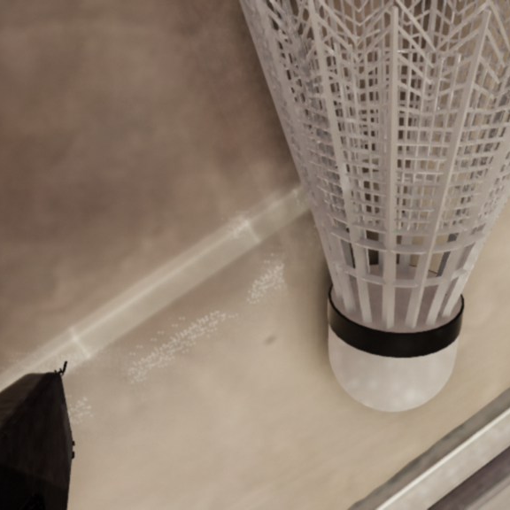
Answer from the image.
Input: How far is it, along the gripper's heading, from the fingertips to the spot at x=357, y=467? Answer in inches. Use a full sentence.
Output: The remaining forward travel before the fingers are even with the spot at x=357, y=467 is 1.7 in.
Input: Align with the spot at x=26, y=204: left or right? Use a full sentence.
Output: To bring the tool in line with the spot at x=26, y=204, nudge it left.
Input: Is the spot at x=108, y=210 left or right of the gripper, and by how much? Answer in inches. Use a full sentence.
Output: Measured left/right from the fingertips, the spot at x=108, y=210 sits 1.6 in to the left.
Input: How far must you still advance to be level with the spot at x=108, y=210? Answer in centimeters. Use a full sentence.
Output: Ignoring sideways offset, the spot at x=108, y=210 is ahead of the fingertips along the gripper's axis by 4.7 cm.
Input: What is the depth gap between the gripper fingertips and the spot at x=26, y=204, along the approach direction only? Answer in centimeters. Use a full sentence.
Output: The axial distance from the jaws to the spot at x=26, y=204 is 4.3 cm.
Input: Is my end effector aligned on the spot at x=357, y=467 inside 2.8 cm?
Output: no
